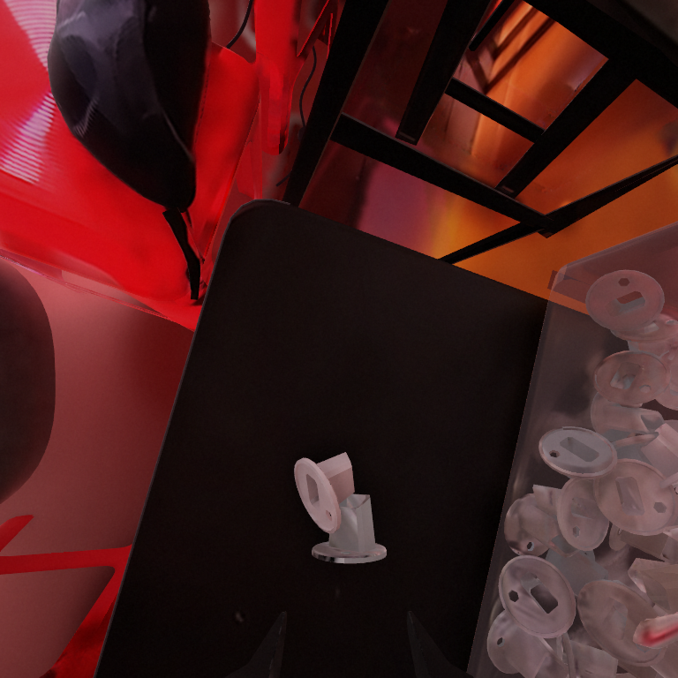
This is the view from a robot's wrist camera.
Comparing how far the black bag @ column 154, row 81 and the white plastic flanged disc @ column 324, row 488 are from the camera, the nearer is the white plastic flanged disc.
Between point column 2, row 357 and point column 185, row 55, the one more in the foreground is point column 185, row 55.
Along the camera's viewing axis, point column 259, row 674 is 10.3 centimeters out.
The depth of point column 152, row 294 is 41.0 centimeters.
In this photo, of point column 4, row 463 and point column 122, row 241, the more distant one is point column 4, row 463.
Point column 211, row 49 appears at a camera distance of 42.7 centimeters.
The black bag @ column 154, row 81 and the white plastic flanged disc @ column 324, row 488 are 41.6 centimeters apart.
